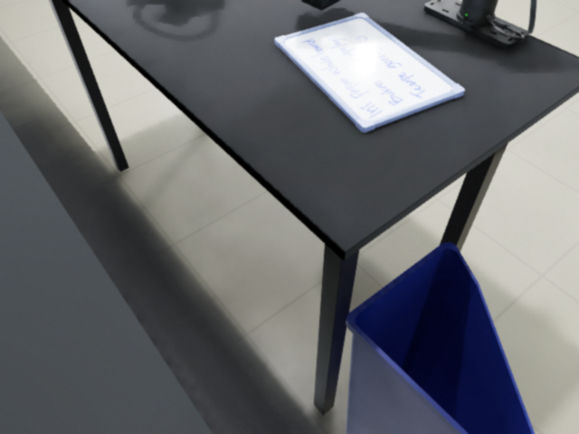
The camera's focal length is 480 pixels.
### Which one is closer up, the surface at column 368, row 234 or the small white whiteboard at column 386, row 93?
surface at column 368, row 234

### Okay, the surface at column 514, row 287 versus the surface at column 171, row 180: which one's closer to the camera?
surface at column 514, row 287

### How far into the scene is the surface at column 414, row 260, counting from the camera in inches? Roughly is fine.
58

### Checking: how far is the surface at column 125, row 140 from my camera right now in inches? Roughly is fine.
73

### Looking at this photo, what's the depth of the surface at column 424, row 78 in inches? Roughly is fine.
31

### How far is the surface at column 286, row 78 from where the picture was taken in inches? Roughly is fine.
32

